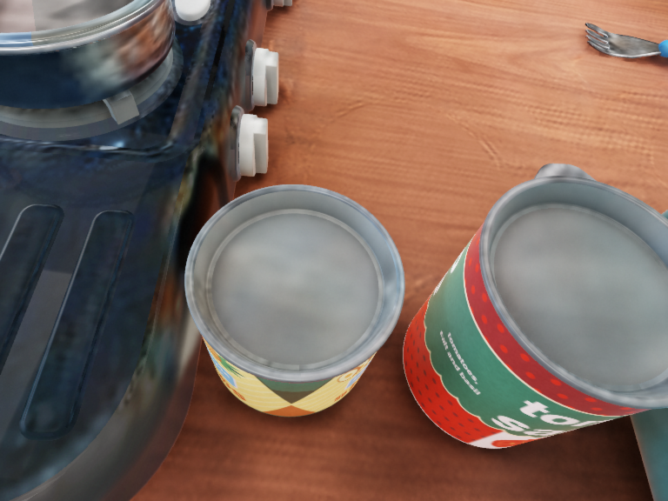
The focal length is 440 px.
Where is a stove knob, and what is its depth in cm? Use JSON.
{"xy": [247, 148], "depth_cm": 19.5}
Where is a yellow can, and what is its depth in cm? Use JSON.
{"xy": [290, 336], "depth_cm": 13.1}
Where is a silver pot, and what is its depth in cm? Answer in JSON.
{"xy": [130, 49], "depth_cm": 15.5}
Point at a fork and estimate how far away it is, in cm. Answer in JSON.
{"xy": [634, 48], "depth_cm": 31.2}
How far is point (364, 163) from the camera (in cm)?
23.4
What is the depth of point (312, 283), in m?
0.141
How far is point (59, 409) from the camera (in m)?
0.118
